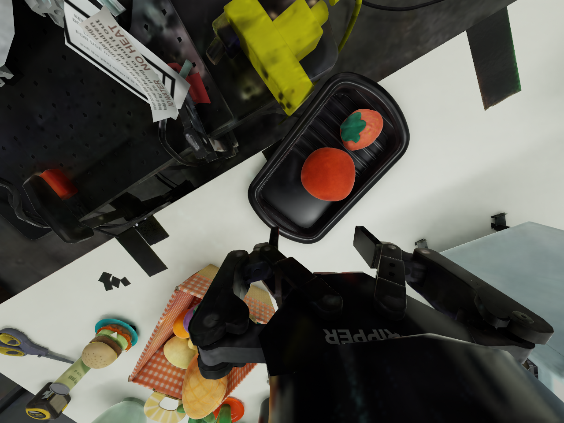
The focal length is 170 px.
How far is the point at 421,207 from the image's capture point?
1.012ft

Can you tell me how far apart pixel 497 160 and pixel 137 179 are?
56.3 cm

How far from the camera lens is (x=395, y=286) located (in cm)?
7.8

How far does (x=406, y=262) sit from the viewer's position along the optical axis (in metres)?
0.113

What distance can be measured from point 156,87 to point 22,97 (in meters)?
0.244

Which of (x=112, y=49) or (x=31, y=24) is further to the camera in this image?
(x=31, y=24)

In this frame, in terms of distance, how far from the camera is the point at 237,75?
0.216 meters

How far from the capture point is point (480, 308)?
7.4cm

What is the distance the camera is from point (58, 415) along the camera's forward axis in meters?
0.481

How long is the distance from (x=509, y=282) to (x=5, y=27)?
0.589 metres

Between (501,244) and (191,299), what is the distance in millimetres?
561

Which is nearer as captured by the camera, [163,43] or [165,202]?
[163,43]

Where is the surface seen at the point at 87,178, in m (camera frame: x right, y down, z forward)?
(-0.279, -0.048, 0.245)

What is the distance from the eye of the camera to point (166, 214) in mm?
323

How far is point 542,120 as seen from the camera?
26.2 cm

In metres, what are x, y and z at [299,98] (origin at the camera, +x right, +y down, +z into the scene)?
(0.018, -0.119, 0.181)

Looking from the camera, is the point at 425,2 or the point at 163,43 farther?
the point at 425,2

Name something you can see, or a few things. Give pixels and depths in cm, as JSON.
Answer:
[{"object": "toy hamburger", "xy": [92, 356], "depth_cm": 35.1}, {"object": "light red fruit", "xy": [359, 122], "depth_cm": 22.9}, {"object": "red round fruit", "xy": [328, 168], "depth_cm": 22.3}, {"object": "tape measure", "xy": [39, 405], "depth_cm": 45.3}, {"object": "teal plate", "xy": [109, 321], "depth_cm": 39.8}]
